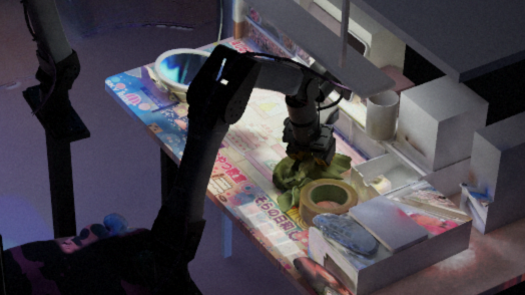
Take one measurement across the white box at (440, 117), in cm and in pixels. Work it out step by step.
True span ≈ 17.4 cm
Edges: (412, 155), (465, 85)
Apparent span = √((465 - 412)² + (155 - 85)²) = 88 px
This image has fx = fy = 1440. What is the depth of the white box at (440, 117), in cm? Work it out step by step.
Distance = focal length · true span / apparent span = 1440 · 17.4 / 88 = 284.7 cm
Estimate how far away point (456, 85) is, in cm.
289.2
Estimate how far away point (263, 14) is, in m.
2.888
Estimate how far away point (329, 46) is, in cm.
278.1
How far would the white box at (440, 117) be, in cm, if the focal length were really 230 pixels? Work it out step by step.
Distance = focal length · true span / apparent span = 230 · 17.4 / 88 = 45.5 cm
